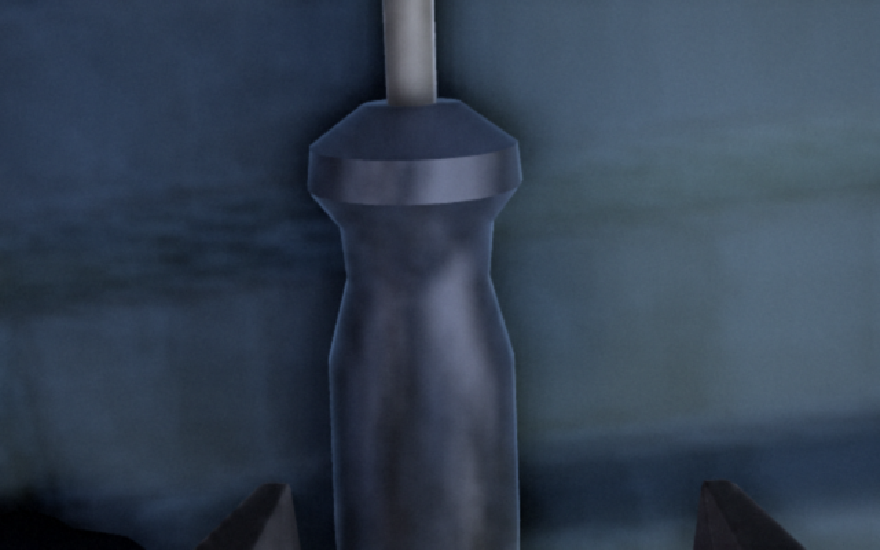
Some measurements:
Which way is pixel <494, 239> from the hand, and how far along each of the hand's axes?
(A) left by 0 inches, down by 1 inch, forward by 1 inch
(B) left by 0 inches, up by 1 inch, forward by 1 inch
B
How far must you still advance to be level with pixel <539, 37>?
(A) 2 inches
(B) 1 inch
B
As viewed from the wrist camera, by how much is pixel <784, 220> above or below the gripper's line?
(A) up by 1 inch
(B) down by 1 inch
A
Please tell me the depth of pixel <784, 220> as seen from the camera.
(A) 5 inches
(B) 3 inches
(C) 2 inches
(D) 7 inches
A
